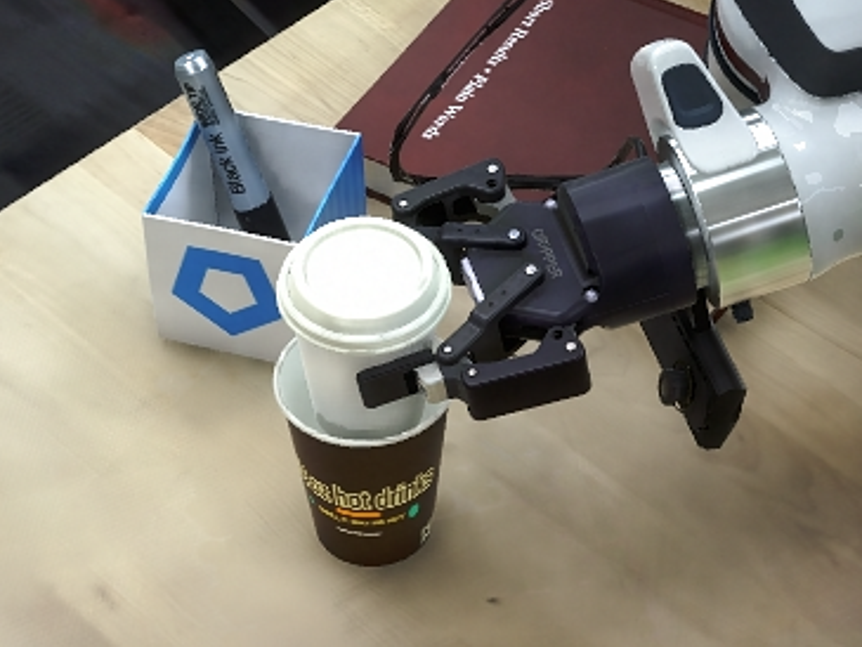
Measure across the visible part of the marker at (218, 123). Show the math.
Real size ≈ 9.2 cm
Edge pixels: (188, 54), (255, 207)
Size in pixels = √((255 − 188)² + (207 − 54)²) = 167 px
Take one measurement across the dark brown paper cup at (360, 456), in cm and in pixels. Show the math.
Real size ≈ 7.3 cm
Edge pixels: (292, 447), (439, 468)
Size in pixels = √((439 − 292)² + (468 − 447)²) = 148 px
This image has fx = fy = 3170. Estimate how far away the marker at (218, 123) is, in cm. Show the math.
Distance = focal length × real size / size in pixels = 3170 × 9.2 / 167 = 174.6 cm
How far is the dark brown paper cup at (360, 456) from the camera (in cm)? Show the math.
Distance = focal length × real size / size in pixels = 3170 × 7.3 / 148 = 156.4 cm
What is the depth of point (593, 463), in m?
1.638
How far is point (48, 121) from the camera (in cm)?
316.2
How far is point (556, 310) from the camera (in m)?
1.494
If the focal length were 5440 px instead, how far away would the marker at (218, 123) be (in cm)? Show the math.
Distance = focal length × real size / size in pixels = 5440 × 9.2 / 167 = 299.7 cm
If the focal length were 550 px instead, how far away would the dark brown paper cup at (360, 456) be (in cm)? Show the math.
Distance = focal length × real size / size in pixels = 550 × 7.3 / 148 = 27.1 cm
